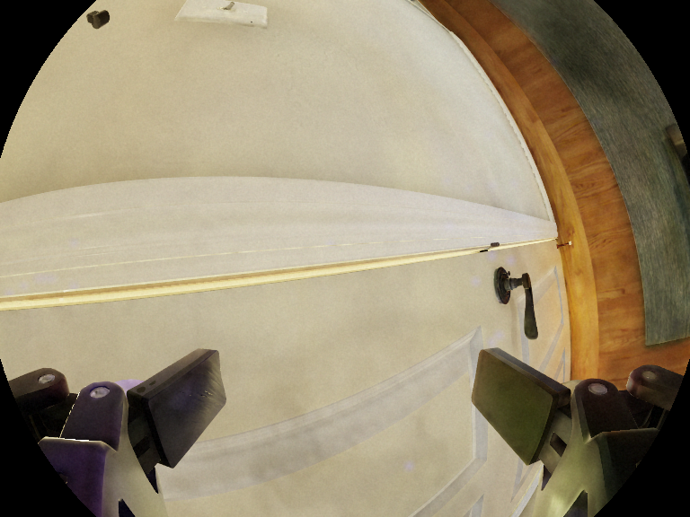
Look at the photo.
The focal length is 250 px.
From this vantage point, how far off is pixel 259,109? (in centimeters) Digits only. 19.0
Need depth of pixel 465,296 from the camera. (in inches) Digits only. 11.6
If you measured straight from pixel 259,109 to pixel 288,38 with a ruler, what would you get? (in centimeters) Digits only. 16.6
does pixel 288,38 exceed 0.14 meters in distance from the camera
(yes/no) yes
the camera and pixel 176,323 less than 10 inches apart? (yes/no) yes
